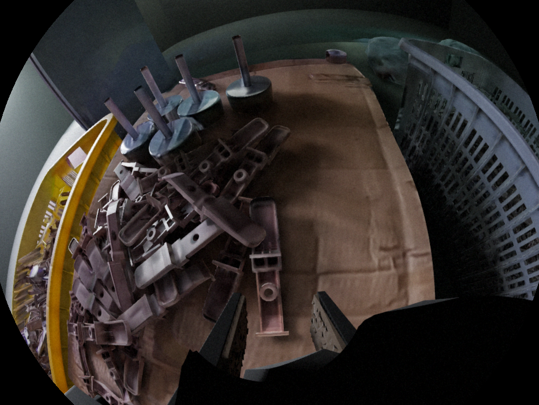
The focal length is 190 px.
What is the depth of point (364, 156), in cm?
17.1
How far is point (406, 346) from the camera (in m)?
0.011
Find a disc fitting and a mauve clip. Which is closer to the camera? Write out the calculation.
Disc fitting: pixel (140, 140), depth ≈ 19.9 cm
Mauve clip: pixel (267, 277), depth ≈ 12.5 cm
Compare the depths: 12.5 < 19.9
Closer: mauve clip
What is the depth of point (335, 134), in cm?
19.0
